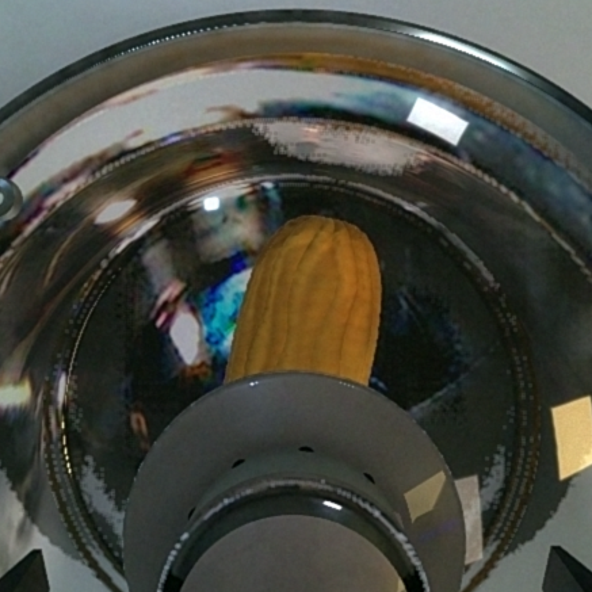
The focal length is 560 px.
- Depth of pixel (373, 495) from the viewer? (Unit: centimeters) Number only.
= 9.6
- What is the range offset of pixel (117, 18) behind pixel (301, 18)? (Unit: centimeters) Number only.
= 14.9
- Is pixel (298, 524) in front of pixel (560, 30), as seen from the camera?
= yes
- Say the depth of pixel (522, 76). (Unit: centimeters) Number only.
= 13.3
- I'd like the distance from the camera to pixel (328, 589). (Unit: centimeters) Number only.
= 8.2
